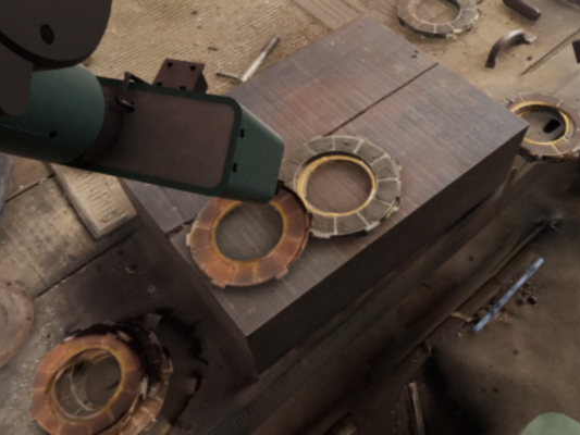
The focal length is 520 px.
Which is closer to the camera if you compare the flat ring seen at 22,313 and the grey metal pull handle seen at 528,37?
The flat ring
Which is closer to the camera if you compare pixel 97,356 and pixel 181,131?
Pixel 181,131
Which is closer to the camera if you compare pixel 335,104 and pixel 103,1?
Pixel 103,1
